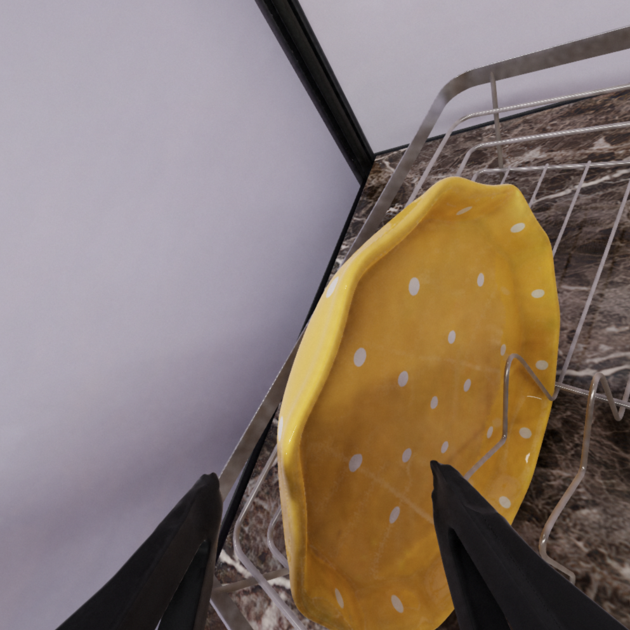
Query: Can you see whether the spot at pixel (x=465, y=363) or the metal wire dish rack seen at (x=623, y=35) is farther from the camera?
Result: The metal wire dish rack seen at (x=623, y=35)
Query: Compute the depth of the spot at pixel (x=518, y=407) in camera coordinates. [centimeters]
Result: 21 centimeters
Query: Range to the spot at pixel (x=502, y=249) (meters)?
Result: 0.18 meters
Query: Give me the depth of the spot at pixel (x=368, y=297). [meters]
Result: 0.12 meters
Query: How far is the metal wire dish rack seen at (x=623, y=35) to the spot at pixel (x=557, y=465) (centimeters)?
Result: 27 centimeters
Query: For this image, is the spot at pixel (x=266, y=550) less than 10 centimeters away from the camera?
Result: No
